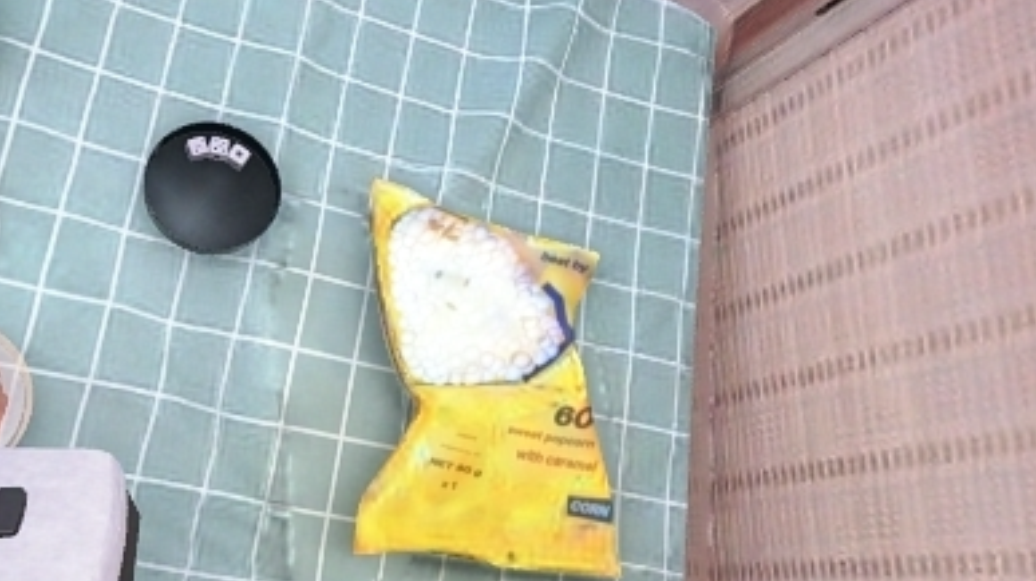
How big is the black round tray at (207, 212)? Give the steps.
Actual span ≈ 8.3 cm
Edge pixels: (145, 188), (280, 188)
Span in pixels = 280 - 145 = 135 px
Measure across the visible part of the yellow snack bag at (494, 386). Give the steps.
Actual span ≈ 21.5 cm
Edge pixels: (486, 561), (502, 228)
Span in pixels = √((502 - 486)² + (561 - 228)²) = 333 px
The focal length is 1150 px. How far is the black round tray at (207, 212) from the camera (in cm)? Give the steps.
Distance = focal length · actual span / span in pixels = 1150 · 8.3 / 135 = 70.7 cm
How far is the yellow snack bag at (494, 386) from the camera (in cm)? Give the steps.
Distance = focal length · actual span / span in pixels = 1150 · 21.5 / 333 = 74.2 cm
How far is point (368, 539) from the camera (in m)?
0.644
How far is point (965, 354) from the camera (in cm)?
67.3
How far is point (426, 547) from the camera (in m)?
0.667
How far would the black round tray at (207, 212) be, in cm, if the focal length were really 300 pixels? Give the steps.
Distance = focal length · actual span / span in pixels = 300 · 8.3 / 135 = 18.4 cm
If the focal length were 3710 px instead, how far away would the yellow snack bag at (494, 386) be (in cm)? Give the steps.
Distance = focal length · actual span / span in pixels = 3710 · 21.5 / 333 = 239.5 cm
